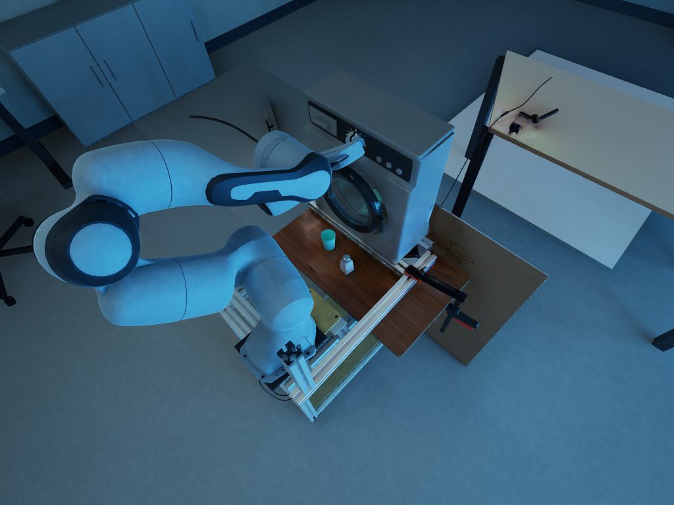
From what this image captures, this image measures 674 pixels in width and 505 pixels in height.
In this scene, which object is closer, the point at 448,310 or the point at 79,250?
the point at 79,250

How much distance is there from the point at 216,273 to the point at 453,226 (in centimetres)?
79.0

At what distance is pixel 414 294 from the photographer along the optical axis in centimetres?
114.3

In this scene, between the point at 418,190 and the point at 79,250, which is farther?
the point at 418,190

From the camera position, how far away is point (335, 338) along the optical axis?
3.597ft

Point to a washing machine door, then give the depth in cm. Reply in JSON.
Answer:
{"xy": [352, 189], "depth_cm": 103.8}

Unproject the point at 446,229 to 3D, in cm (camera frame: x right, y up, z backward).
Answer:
(36.0, 7.5, -117.6)

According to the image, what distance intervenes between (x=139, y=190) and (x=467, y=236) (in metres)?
0.920

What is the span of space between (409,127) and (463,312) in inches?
33.62

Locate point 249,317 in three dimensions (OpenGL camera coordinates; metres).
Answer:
(-0.267, -0.199, -1.086)

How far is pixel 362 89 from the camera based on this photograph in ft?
3.085

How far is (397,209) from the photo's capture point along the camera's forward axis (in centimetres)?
95.0

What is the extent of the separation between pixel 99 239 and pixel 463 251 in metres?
1.028

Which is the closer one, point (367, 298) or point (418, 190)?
point (418, 190)

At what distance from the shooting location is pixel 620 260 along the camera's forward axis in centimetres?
200.0

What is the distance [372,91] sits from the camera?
0.933 meters

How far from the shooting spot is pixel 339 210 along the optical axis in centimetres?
116.1

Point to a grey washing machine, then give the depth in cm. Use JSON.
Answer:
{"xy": [414, 179], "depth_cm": 85.5}

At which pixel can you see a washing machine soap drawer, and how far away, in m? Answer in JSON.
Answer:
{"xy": [326, 122], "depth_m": 0.951}

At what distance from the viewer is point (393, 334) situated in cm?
107.6
